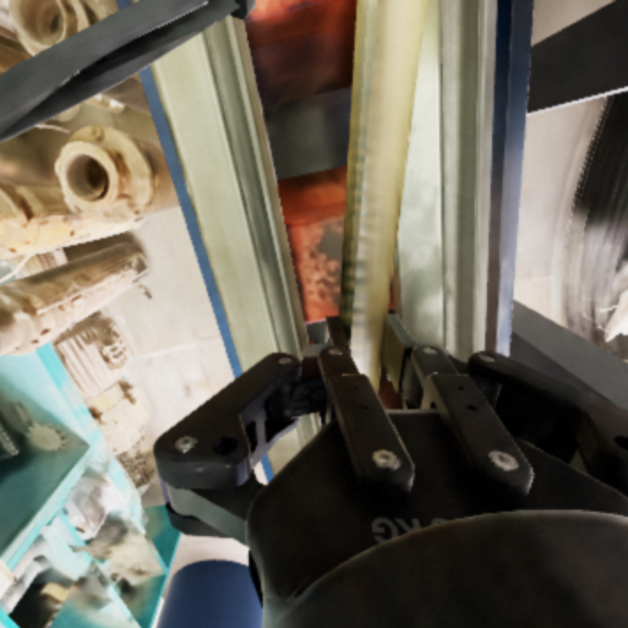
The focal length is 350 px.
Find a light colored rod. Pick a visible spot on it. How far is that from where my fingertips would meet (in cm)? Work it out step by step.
Where the fingertips would meet: at (360, 333), depth ≈ 17.3 cm
Light colored rod: at (383, 66), depth ≈ 11.4 cm
Ahead = object depth − fingertip depth = 11.4 − 17.3 = -5.9 cm
Right of the fingertips ≈ -0.3 cm
Down from the fingertips ≈ -8.7 cm
Straight-line distance = √(ahead² + right² + down²) = √((-5.9)² + (-0.3)² + (-8.7)²) = 10.5 cm
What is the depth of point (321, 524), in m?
0.07
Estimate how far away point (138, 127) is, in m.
0.97
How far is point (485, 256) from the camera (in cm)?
32.9
